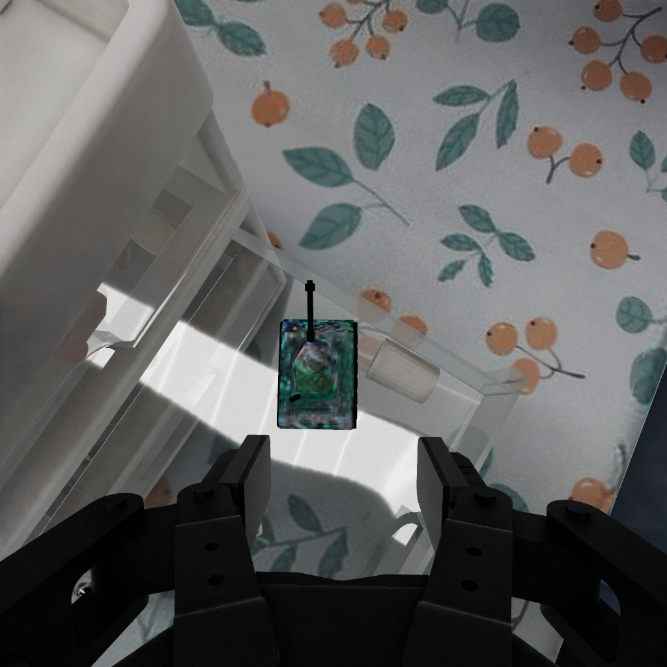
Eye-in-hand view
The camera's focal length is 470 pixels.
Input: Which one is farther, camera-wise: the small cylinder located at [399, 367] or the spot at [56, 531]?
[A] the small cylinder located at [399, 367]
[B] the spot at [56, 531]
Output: A
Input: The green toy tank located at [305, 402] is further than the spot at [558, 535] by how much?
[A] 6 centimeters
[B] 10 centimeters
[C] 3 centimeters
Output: B
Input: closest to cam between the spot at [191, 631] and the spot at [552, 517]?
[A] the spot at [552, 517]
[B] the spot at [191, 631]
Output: B
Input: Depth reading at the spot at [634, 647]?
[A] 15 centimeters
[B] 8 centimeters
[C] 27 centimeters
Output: B
